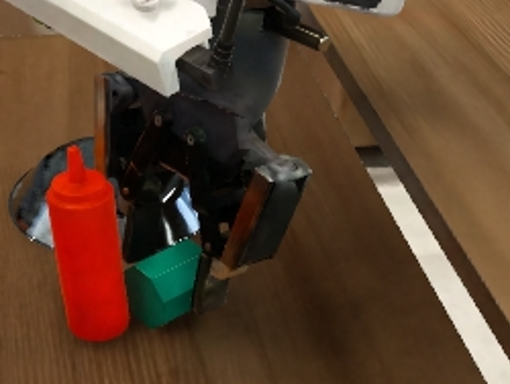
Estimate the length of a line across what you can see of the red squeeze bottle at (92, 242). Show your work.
True size ≈ 3.4 cm
Endpoints: (55, 247), (120, 239)
Size in pixels = √((120 − 55)² + (247 − 239)²) = 65 px
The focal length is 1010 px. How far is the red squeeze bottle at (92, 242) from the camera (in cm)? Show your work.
Distance = focal length × true size / size in pixels = 1010 × 3.4 / 65 = 52.8 cm
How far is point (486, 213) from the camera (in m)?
0.459
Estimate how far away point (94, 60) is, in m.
0.844
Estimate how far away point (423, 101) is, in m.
0.544
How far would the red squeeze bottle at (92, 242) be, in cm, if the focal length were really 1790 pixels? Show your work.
Distance = focal length × true size / size in pixels = 1790 × 3.4 / 65 = 93.6 cm
